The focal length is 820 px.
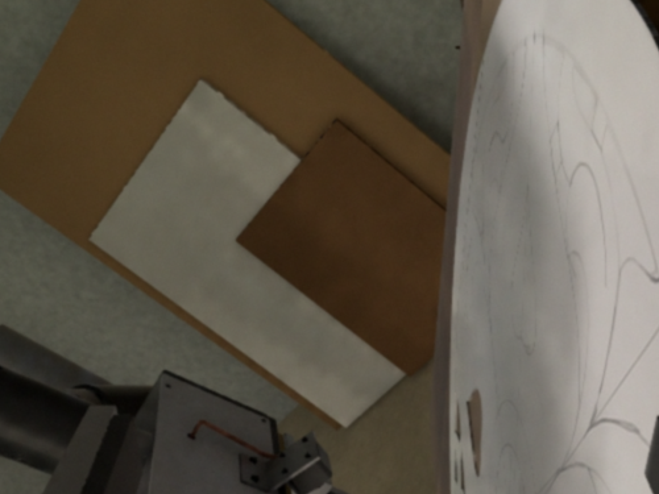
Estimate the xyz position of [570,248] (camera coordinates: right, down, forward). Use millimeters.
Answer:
(95, 1, 320)

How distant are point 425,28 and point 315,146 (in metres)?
0.393

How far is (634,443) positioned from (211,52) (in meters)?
1.837

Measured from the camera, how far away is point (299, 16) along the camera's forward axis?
1.986 m

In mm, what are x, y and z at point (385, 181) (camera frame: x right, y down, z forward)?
(137, -161, 2009)

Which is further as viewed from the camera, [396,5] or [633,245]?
[396,5]

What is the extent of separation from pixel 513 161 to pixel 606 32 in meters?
0.169

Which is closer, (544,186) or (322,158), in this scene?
(544,186)

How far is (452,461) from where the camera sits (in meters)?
0.726

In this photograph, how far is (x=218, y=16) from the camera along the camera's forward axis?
1.919m

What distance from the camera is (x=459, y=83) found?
2.371ft

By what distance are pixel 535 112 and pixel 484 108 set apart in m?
0.162

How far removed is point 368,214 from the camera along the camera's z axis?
2.063 m

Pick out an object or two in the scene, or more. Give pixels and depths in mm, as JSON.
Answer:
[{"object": "off-white board", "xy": [228, 152], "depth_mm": 2073}, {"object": "reddish-brown board", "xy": [349, 207], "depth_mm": 2065}]

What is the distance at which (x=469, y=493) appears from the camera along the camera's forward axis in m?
0.613

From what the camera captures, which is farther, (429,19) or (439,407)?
(429,19)

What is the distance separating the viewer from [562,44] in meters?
0.333

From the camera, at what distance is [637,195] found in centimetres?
24.2
